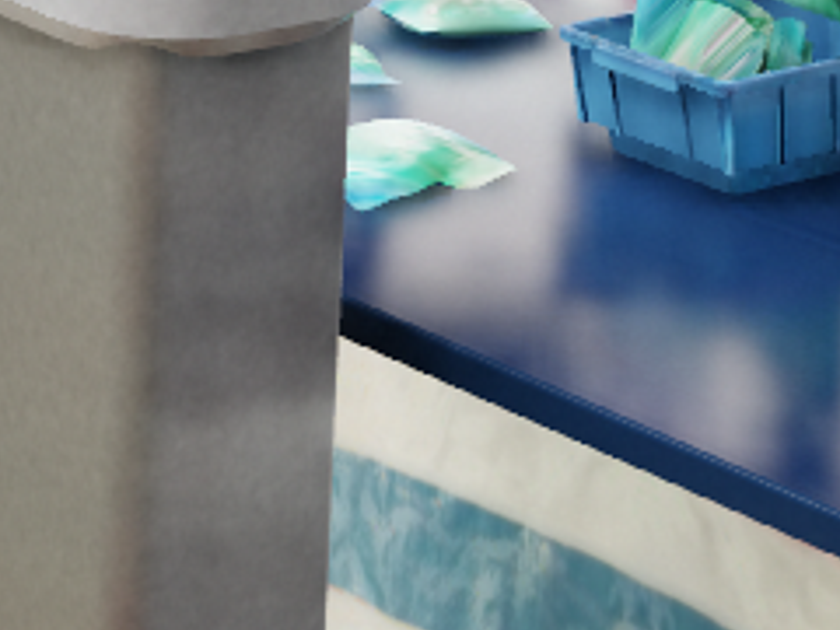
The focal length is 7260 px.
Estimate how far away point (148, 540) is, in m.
2.509
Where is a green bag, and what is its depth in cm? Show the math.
Position in the image: (460, 15)
Edge pixels: (378, 8), (545, 18)
Size in pixels = sqrt((545 - 378)^2 + (18 - 8)^2) = 167 px
Real size ≈ 6.8 cm
Distance = focal length * real size / size in pixels = 7260 * 6.8 / 167 = 295.6 cm
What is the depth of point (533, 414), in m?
2.546
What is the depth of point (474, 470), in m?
3.247
